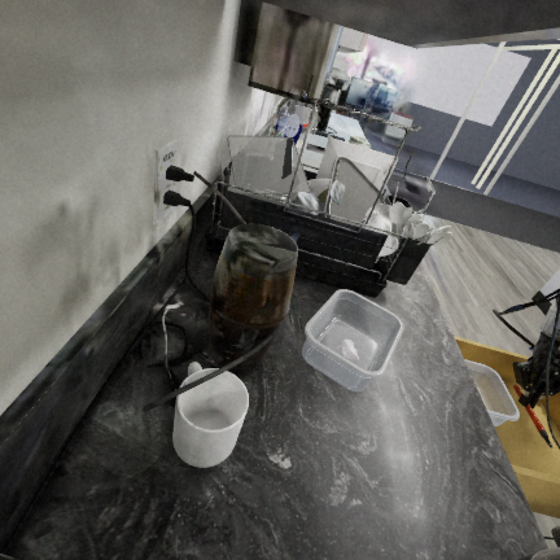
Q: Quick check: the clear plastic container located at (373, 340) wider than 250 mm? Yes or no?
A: No.
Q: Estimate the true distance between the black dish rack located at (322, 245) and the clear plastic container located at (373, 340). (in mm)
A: Roughly 219 mm.
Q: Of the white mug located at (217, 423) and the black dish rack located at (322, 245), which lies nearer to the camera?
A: The white mug.
